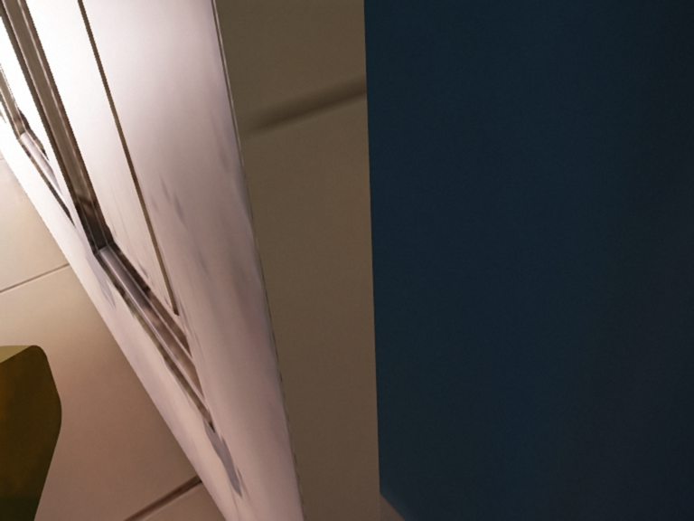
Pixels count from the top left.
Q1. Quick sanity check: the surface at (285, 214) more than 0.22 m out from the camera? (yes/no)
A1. No

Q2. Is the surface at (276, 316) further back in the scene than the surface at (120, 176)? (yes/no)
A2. No

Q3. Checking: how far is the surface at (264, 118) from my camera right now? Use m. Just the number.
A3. 0.119

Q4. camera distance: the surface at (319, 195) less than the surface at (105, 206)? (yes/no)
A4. Yes

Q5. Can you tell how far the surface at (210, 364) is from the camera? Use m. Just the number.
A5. 0.232

